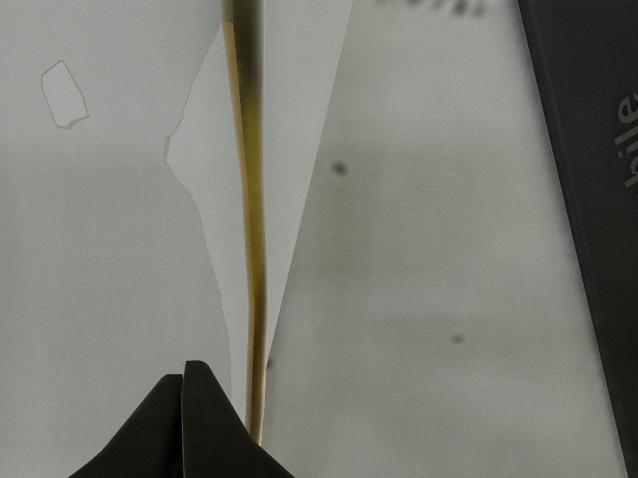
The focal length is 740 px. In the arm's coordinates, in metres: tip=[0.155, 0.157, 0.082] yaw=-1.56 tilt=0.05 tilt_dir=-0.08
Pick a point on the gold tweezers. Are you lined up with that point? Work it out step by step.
Gold tweezers: pixel (250, 91)
Going straight down, the gripper lands at: (188, 336)
Gap right in the picture ≈ 0.010 m
Gap up in the picture ≈ 0.048 m
Picture right, in the arm's axes = (cos(yaw), sin(yaw)) = (cos(-1.56), sin(-1.56)) = (0.011, -1.000)
Picture up, in the arm's axes = (-sin(yaw), cos(yaw)) = (1.000, 0.011)
Move = gap right * picture right + gap up * picture up = 0.010 * (0.011, -1.000) + 0.048 * (1.000, 0.011) = (0.048, -0.009) m
Target = tip + move = (0.155, 0.157) + (0.048, -0.009) = (0.203, 0.148) m
Length of the move = sqrt(0.048^2 + (-0.009)^2) = 0.049 m
Lined up (within 0.02 m)? 0.049 >= 0.02, so no
